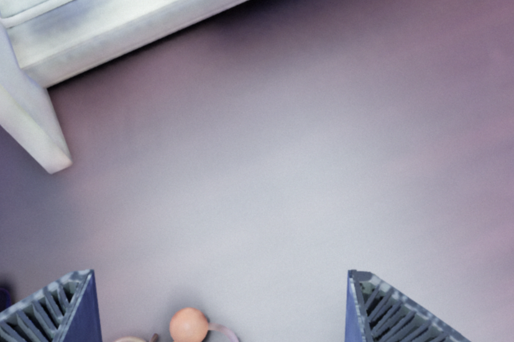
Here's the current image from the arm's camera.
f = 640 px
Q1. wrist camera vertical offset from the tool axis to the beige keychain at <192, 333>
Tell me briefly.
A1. 79mm down in the tool frame.

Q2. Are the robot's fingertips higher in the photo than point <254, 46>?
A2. No.

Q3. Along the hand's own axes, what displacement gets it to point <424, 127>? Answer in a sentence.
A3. You'd move 79mm right, 17mm down and 147mm forward.

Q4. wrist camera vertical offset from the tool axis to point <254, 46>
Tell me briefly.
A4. 12mm up in the tool frame.

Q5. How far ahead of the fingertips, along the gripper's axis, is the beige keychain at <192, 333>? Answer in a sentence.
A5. It's 84mm.

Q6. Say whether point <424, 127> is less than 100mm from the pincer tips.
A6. no

